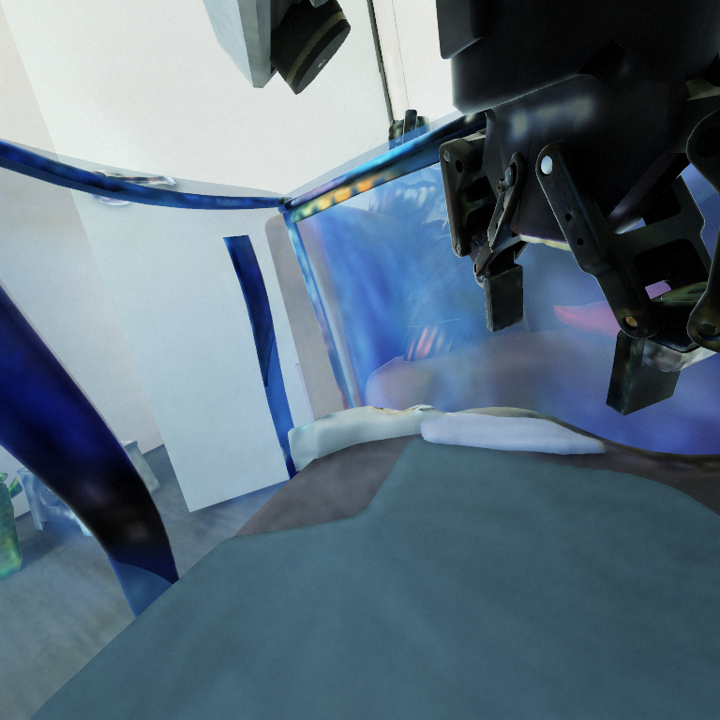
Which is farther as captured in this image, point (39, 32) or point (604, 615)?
point (39, 32)

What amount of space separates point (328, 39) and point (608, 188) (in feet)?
0.317

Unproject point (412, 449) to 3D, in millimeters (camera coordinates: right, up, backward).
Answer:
(29, -49, -167)

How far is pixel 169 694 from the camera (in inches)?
2.97

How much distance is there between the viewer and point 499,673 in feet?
0.206

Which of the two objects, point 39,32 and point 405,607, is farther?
point 39,32

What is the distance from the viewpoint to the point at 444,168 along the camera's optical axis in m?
0.164

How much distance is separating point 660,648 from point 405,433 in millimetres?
149

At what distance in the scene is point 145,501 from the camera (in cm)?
12.5

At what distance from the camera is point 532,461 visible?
146 millimetres

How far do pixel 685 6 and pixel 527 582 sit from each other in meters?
0.138

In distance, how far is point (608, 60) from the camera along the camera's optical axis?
0.258ft

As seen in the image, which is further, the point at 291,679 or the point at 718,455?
the point at 718,455

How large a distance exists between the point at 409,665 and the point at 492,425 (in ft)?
0.444

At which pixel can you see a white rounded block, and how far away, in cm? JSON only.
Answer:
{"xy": [502, 436], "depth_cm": 16.7}

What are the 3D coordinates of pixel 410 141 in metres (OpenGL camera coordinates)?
(0.032, 0.138, -0.192)

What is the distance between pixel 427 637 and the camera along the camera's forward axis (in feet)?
0.233

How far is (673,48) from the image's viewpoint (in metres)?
0.070
